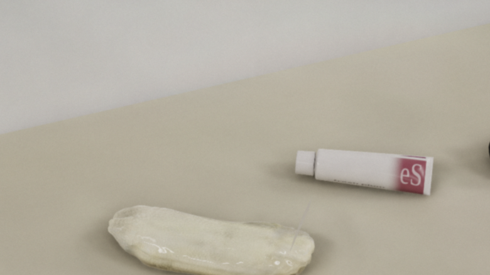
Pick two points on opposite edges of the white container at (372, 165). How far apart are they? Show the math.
Real span ≈ 3.7 cm
Edge pixels: (371, 187), (374, 152)
Apparent span = √((374 − 371)² + (187 − 152)²) = 35 px
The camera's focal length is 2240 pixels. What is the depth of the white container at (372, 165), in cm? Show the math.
Depth = focal length × real span ÷ apparent span = 2240 × 3.7 ÷ 35 = 236.8 cm
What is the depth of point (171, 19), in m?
2.473
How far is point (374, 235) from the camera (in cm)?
235.5
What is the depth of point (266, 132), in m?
2.488
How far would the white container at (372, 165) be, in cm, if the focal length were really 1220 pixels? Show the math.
Depth = focal length × real span ÷ apparent span = 1220 × 3.7 ÷ 35 = 129.0 cm
